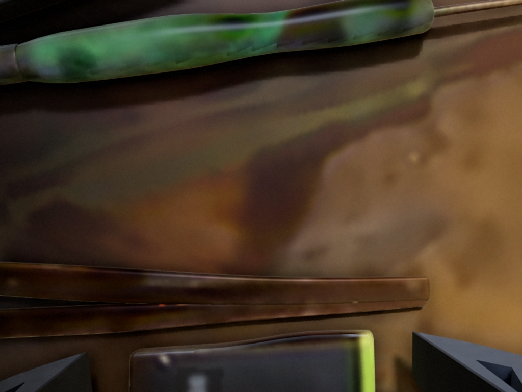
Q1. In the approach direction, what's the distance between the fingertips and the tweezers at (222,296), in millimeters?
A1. 11 millimeters

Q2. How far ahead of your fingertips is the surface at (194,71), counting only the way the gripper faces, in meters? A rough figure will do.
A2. 0.02 meters

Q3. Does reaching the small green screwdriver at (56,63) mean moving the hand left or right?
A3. left

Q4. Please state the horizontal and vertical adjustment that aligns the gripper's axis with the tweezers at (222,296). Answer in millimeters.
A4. left by 7 millimeters / up by 18 millimeters

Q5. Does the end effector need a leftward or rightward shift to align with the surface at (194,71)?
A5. left

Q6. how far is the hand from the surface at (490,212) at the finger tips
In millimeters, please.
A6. 69 millimeters

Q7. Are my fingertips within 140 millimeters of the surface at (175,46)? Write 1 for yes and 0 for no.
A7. 1

